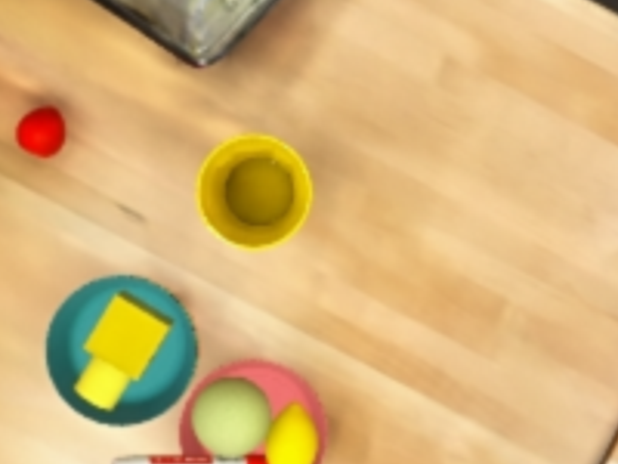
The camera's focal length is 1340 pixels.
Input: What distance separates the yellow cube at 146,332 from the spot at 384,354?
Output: 8.1 inches.
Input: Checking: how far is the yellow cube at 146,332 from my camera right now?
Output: 41.7 inches.
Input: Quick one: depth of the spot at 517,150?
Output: 44.3 inches.
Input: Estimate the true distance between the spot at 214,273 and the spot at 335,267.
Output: 4.0 inches.
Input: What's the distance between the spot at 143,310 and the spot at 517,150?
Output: 13.4 inches.
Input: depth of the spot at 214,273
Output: 44.4 inches.
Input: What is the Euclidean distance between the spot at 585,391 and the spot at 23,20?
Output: 22.3 inches.
